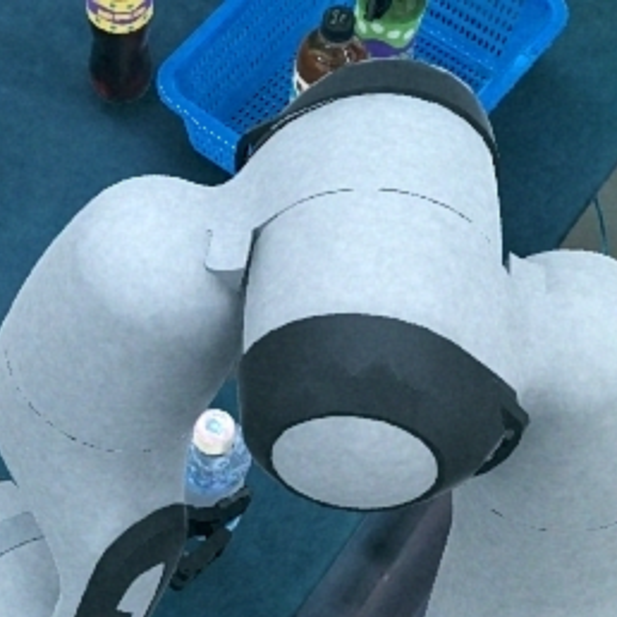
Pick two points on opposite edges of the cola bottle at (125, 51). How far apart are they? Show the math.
True size ≈ 5.8 cm
Endpoints: (90, 51), (150, 51)
Size in the image = 150 - 90 = 60 px
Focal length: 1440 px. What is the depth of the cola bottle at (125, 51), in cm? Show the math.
Distance from the camera = focal length * true size / size in the image = 1440 * 5.8 / 60 = 139.2 cm
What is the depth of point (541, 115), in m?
1.460
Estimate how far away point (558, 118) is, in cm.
145.9
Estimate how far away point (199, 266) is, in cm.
63.2
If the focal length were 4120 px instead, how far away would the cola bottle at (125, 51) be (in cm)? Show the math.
Distance from the camera = focal length * true size / size in the image = 4120 * 5.8 / 60 = 398.3 cm
